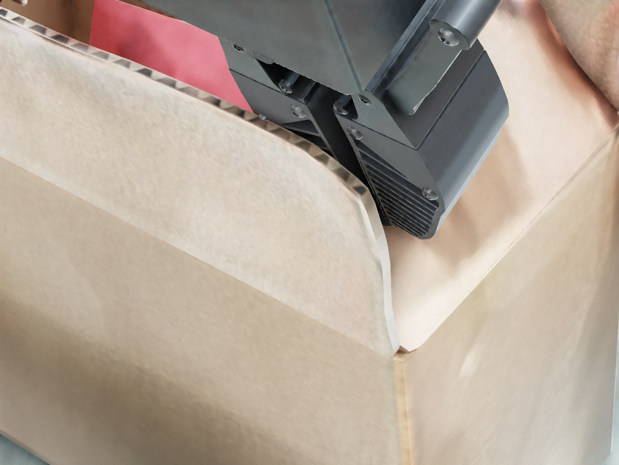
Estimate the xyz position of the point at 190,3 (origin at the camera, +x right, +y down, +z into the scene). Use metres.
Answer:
(-0.022, -0.043, 0.365)

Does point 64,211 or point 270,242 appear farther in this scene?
point 64,211

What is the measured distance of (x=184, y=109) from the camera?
0.458 m

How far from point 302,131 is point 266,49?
0.249 ft

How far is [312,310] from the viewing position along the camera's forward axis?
0.478 metres

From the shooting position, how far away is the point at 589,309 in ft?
1.818

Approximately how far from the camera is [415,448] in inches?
19.35

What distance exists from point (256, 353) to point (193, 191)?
0.176 feet

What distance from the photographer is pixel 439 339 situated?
0.478 meters

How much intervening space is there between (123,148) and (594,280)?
145 mm

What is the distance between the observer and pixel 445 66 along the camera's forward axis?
1.190 ft

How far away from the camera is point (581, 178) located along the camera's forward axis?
0.514m

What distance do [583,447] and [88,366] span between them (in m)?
0.152

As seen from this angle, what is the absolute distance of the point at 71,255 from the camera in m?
0.542

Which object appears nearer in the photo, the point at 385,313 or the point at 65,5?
the point at 385,313

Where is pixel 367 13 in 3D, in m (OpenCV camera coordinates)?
(0.010, -0.038, 0.339)

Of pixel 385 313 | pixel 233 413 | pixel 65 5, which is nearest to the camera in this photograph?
pixel 385 313

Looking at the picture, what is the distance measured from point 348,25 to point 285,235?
13.7 cm

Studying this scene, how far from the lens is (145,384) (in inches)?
22.00

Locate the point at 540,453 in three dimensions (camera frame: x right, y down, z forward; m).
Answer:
(0.067, 0.064, 0.565)

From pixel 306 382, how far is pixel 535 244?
70mm

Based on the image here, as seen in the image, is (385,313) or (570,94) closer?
(385,313)

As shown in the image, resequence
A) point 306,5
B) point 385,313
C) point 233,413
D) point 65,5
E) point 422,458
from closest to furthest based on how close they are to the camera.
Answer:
1. point 306,5
2. point 385,313
3. point 422,458
4. point 233,413
5. point 65,5
